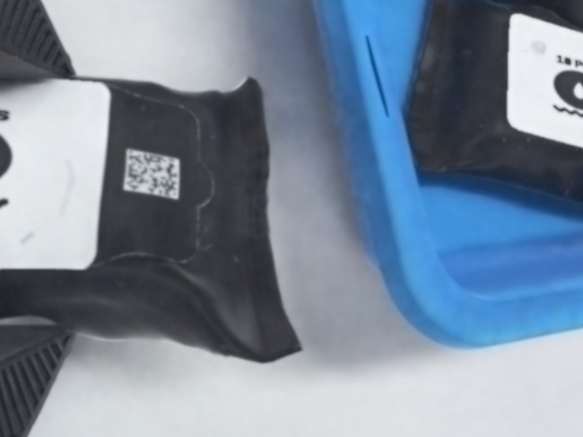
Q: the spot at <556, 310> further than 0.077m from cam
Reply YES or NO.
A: YES.
